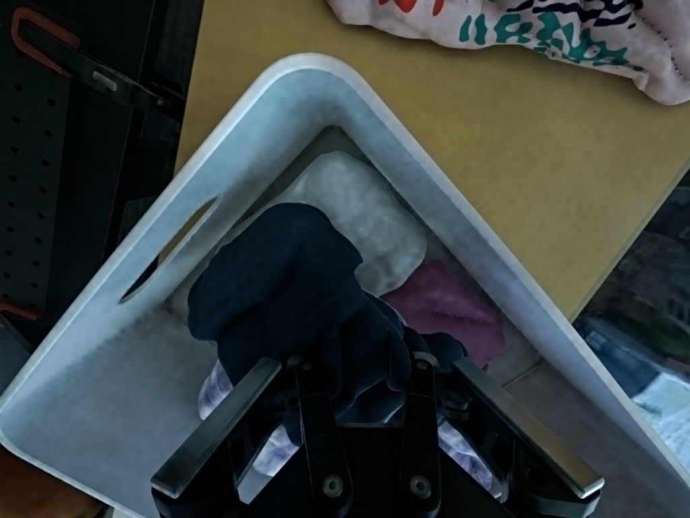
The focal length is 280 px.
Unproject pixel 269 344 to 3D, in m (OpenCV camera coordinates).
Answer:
(-0.044, 0.050, 0.165)

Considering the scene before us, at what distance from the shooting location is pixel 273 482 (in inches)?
3.56

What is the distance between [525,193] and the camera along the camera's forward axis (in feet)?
0.909

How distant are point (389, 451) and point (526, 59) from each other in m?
0.307

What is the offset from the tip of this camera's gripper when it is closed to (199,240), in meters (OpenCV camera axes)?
(-0.124, -0.062, 0.040)

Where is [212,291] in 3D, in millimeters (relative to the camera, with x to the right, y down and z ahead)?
(-81, 20, 175)

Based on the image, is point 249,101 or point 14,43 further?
point 14,43

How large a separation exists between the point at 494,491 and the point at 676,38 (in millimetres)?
400

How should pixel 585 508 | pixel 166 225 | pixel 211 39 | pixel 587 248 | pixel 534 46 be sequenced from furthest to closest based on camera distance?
pixel 587 248
pixel 211 39
pixel 534 46
pixel 166 225
pixel 585 508

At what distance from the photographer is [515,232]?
0.952 feet

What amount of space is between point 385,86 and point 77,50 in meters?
0.237

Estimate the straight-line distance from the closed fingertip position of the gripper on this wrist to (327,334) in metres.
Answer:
0.046

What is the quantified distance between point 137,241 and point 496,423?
170 millimetres

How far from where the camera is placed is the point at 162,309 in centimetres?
30.9

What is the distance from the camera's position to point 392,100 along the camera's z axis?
25.1cm

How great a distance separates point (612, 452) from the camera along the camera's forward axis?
0.800 ft

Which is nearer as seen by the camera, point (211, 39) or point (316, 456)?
point (316, 456)

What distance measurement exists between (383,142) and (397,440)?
12.9 centimetres

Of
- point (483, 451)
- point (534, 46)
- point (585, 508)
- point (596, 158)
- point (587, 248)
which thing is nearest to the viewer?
point (585, 508)

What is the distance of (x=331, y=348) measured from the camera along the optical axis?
14.2cm

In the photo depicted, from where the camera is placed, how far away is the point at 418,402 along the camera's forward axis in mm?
111

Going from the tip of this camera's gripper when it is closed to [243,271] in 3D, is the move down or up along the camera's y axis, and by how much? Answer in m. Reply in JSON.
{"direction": "up", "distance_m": 0.041}

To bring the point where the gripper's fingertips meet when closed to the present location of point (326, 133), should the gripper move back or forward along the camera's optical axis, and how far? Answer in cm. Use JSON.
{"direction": "forward", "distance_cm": 7.2}

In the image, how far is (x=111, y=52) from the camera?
0.752 feet

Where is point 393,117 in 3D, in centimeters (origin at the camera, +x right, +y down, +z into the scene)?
(1.9, -5.5, 11.1)

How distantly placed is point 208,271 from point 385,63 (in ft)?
0.724

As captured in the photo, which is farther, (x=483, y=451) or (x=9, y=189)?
(x=9, y=189)
